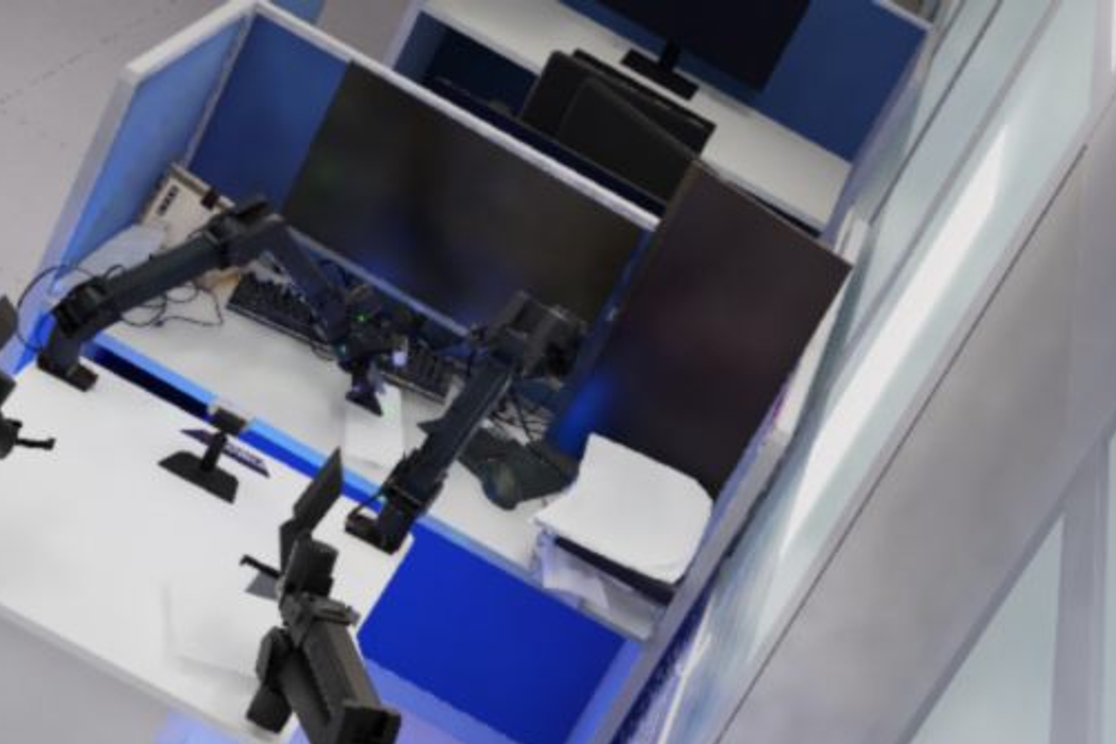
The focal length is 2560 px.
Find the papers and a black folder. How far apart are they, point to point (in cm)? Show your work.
Papers: at (644, 520), depth ≈ 445.9 cm
Black folder: at (633, 578), depth ≈ 431.7 cm
Gap in the image plane ≈ 9.6 cm
Depth gap = 445.9 − 431.7 = 14.2 cm
Distance = √(gap in the image plane² + depth gap²) = √(9.6² + 14.2²) = 17.1 cm
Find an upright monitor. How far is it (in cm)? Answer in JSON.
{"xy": [669, 393], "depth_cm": 467.1}
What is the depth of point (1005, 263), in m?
2.978
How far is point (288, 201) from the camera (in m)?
4.743
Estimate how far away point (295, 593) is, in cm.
355.6
